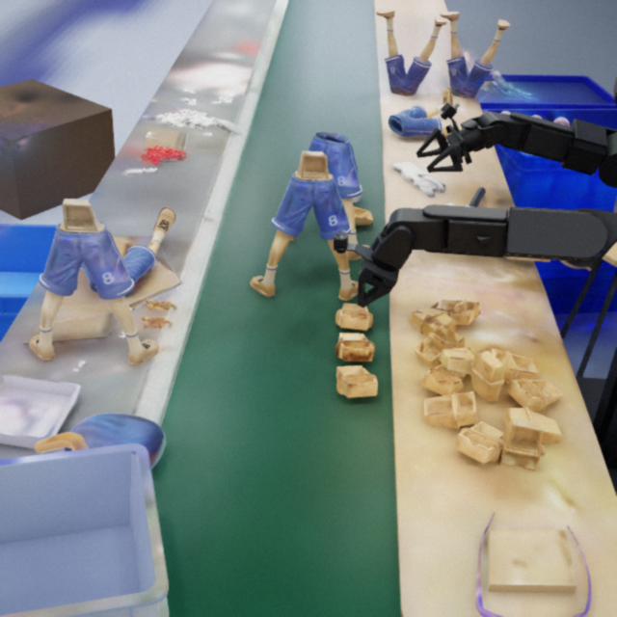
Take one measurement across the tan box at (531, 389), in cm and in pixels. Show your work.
Physical span ≈ 6.8 cm
Edge pixels: (520, 378), (547, 405)
Span in pixels = √((547 - 520)² + (405 - 378)²) = 38 px
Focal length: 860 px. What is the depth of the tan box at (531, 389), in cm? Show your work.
Distance = focal length × physical span / span in pixels = 860 × 6.8 / 38 = 153.9 cm
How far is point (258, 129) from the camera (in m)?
2.59
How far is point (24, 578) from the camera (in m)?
1.14
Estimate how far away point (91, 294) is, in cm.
173.7
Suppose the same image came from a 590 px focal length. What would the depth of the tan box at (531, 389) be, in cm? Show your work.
Distance = focal length × physical span / span in pixels = 590 × 6.8 / 38 = 105.6 cm
